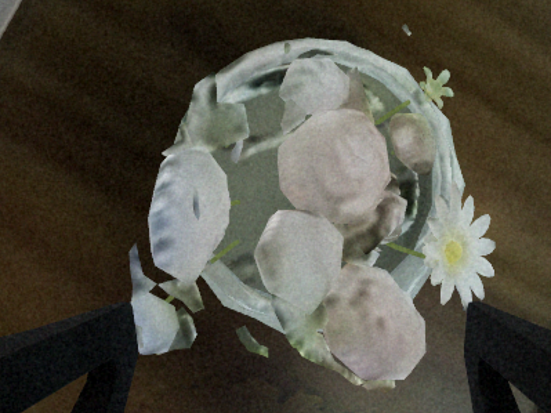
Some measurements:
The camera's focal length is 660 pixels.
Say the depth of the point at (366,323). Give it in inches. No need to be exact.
7in
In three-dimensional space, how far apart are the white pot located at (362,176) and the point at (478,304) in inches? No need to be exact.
2in
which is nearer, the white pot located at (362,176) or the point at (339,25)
the white pot located at (362,176)
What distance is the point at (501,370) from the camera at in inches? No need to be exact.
5in
